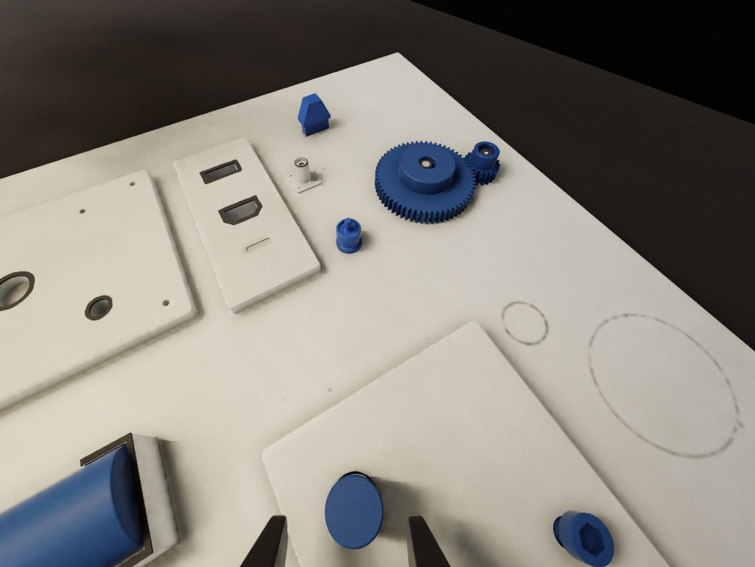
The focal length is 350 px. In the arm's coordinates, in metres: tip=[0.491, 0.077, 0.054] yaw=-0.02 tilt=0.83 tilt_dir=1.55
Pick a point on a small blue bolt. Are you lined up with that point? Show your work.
Small blue bolt: pixel (586, 546)
Where the gripper would land if it went straight down: (350, 515)
Error right in the picture ≈ 0.075 m
Error up in the picture ≈ -0.005 m
Picture right, in the arm's axes = (cos(yaw), sin(yaw)) = (cos(-0.02), sin(-0.02)) = (1.000, -0.020)
Picture up, in the arm's axes = (-sin(yaw), cos(yaw)) = (0.020, 1.000)
Move = error right · picture right + error up · picture up = 0.075 · (1.000, -0.020) + (-0.005) · (0.020, 1.000) = (0.075, -0.007) m
Goal = tip + move = (0.491, 0.077) + (0.075, -0.007) = (0.566, 0.070) m
Distance to move = √(0.075² + (-0.007)²) = 0.075 m
Lined up (within 0.02 m)? 0.075 ≥ 0.02, so no
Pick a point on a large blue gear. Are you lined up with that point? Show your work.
Large blue gear: pixel (413, 185)
Where the gripper would land if it went straight down: (350, 515)
Error right in the picture ≈ 0.036 m
Error up in the picture ≈ 0.154 m
Picture right, in the arm's axes = (cos(yaw), sin(yaw)) = (cos(-0.02), sin(-0.02)) = (1.000, -0.020)
Picture up, in the arm's axes = (-sin(yaw), cos(yaw)) = (0.020, 1.000)
Move = error right · picture right + error up · picture up = 0.036 · (1.000, -0.020) + 0.154 · (0.020, 1.000) = (0.039, 0.153) m
Goal = tip + move = (0.491, 0.077) + (0.039, 0.153) = (0.530, 0.230) m
Distance to move = √(0.039² + 0.153²) = 0.158 m
Lined up (within 0.02 m)? 0.158 ≥ 0.02, so no
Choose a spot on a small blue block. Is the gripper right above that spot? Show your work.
Small blue block: pixel (311, 107)
Where the gripper would land if it went straight down: (350, 515)
Error right in the picture ≈ -0.027 m
Error up in the picture ≈ 0.216 m
Picture right, in the arm's axes = (cos(yaw), sin(yaw)) = (cos(-0.02), sin(-0.02)) = (1.000, -0.020)
Picture up, in the arm's axes = (-sin(yaw), cos(yaw)) = (0.020, 1.000)
Move = error right · picture right + error up · picture up = -0.027 · (1.000, -0.020) + 0.216 · (0.020, 1.000) = (-0.023, 0.217) m
Goal = tip + move = (0.491, 0.077) + (-0.023, 0.217) = (0.468, 0.294) m
Distance to move = √((-0.023)² + 0.217²) = 0.218 m
Lined up (within 0.02 m)? 0.218 ≥ 0.02, so no
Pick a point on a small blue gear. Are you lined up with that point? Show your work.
Small blue gear: pixel (482, 163)
Where the gripper would land if it went straight down: (350, 515)
Error right in the picture ≈ 0.081 m
Error up in the picture ≈ 0.171 m
Picture right, in the arm's axes = (cos(yaw), sin(yaw)) = (cos(-0.02), sin(-0.02)) = (1.000, -0.020)
Picture up, in the arm's axes = (-sin(yaw), cos(yaw)) = (0.020, 1.000)
Move = error right · picture right + error up · picture up = 0.081 · (1.000, -0.020) + 0.171 · (0.020, 1.000) = (0.084, 0.169) m
Goal = tip + move = (0.491, 0.077) + (0.084, 0.169) = (0.575, 0.246) m
Distance to move = √(0.084² + 0.169²) = 0.189 m
Lined up (within 0.02 m)? 0.189 ≥ 0.02, so no
